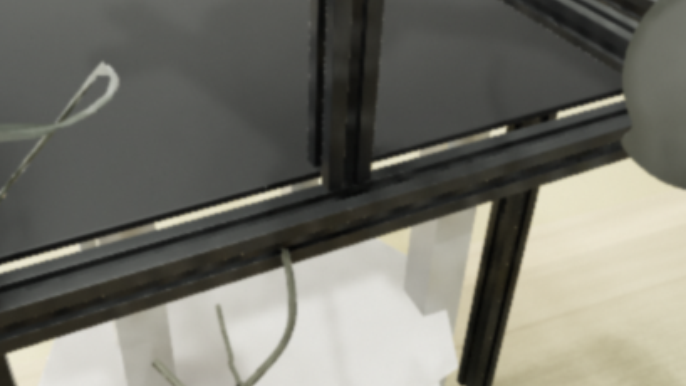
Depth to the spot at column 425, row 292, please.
732mm

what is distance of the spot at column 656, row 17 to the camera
199mm

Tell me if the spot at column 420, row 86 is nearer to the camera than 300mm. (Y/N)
N

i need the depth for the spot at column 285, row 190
1063mm

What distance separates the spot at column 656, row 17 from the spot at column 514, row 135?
338mm

